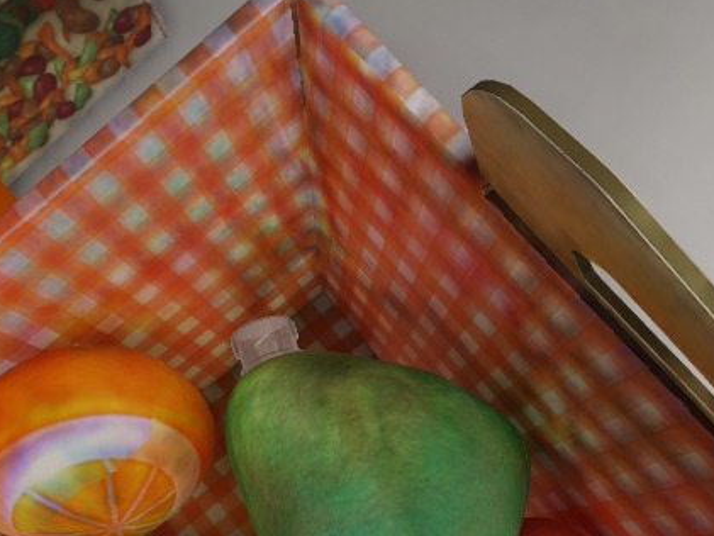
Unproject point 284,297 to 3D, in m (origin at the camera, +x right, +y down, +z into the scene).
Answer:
(-0.022, 0.011, 0.193)

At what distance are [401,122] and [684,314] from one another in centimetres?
6.3

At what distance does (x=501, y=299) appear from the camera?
0.125 meters

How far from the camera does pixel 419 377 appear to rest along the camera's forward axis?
0.126 m

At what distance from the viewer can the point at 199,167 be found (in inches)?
5.30

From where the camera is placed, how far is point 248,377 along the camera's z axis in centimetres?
13.8

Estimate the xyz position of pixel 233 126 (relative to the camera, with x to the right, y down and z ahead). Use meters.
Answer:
(-0.024, -0.025, 0.134)

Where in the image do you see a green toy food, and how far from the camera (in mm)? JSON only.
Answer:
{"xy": [380, 504], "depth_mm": 110}

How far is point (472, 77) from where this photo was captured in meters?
0.229

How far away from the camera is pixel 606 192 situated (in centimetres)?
6.8

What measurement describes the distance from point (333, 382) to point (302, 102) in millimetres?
57

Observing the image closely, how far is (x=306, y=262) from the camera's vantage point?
187 millimetres

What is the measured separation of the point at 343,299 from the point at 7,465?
0.334ft

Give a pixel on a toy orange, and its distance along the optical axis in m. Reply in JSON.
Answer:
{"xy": [22, 467], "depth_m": 0.120}

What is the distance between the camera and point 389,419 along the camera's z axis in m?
0.117
